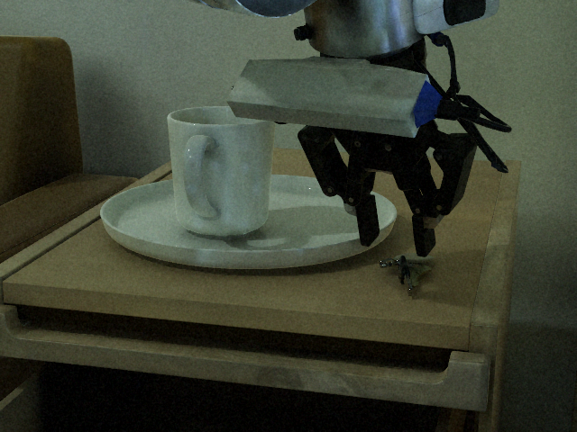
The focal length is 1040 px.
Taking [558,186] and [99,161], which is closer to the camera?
[558,186]

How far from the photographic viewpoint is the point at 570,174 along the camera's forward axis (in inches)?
55.20

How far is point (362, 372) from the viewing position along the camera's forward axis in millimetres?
734

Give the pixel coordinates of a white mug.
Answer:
(206, 153)

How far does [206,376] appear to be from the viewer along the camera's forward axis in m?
0.757

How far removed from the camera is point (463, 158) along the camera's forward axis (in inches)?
28.79

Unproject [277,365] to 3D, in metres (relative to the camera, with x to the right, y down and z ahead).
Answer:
(-0.008, 0.107, 0.743)

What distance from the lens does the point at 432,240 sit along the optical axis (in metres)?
0.808

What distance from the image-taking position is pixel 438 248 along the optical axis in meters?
0.894

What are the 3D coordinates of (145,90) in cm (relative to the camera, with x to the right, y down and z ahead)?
(-20.7, -18.2, 151.5)

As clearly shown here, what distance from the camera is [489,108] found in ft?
4.611

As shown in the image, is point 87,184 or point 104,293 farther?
point 87,184

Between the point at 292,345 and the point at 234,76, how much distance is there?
2.559ft

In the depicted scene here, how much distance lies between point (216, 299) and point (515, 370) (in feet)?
2.721

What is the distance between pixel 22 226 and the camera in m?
1.088

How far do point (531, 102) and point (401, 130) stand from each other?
2.619ft

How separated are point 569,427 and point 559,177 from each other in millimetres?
366

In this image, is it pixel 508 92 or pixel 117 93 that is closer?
pixel 508 92
